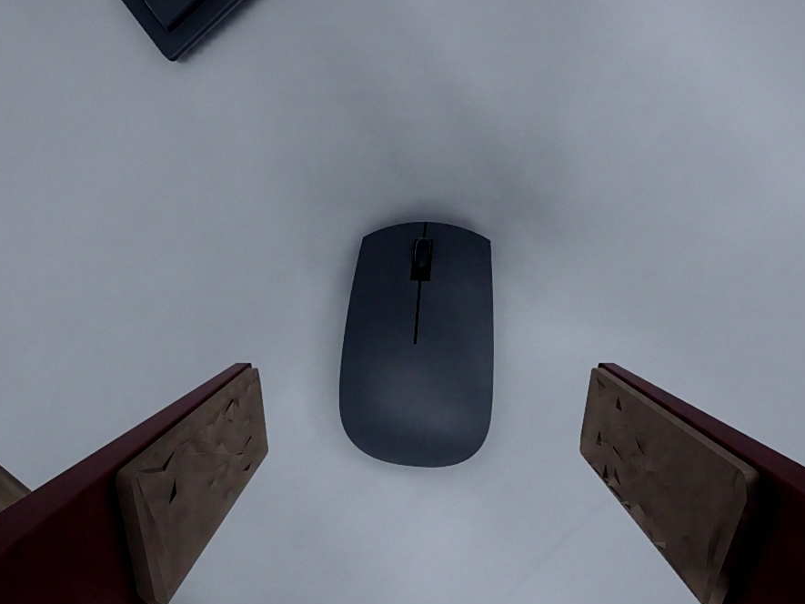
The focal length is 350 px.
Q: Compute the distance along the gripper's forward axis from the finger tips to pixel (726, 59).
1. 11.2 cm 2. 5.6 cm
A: 1
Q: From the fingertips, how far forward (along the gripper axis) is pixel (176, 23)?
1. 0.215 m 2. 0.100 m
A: 2
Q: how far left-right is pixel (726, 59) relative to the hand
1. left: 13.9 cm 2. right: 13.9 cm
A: 2
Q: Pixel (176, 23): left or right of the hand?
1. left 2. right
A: 1
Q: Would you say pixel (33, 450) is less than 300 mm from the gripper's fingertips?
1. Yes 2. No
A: 1
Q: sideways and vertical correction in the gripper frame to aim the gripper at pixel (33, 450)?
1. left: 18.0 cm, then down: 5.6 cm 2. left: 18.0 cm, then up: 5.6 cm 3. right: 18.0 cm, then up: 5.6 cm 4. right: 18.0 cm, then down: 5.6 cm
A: 1
